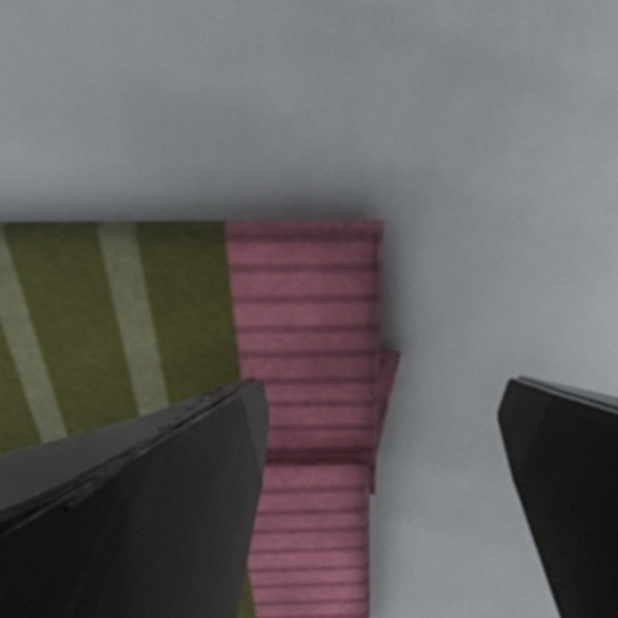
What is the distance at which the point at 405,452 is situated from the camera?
137mm

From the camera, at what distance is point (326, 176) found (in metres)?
0.106

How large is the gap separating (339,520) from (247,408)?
0.065m

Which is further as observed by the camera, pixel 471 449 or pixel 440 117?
pixel 471 449

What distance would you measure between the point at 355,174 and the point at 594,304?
66mm

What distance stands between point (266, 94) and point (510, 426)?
0.079 metres

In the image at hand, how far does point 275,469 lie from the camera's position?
12.1 centimetres

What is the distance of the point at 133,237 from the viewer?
10.5cm

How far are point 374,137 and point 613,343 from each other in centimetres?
7.9

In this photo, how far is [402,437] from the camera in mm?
135

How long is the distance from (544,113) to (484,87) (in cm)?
1.4

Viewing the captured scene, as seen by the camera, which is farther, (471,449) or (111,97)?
(471,449)

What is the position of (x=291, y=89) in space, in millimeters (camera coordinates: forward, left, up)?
(99, 3, 43)

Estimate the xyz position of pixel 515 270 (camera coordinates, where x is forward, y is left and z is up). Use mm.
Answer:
(112, -48, 9)

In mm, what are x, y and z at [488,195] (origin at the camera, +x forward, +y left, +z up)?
(105, -39, 25)

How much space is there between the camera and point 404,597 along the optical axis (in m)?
0.164

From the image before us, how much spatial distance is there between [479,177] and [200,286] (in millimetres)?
64

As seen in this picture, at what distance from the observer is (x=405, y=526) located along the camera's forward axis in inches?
5.88

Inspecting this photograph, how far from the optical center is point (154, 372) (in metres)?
0.118

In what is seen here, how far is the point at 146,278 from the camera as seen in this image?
0.108 meters

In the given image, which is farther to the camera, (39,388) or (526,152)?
(39,388)
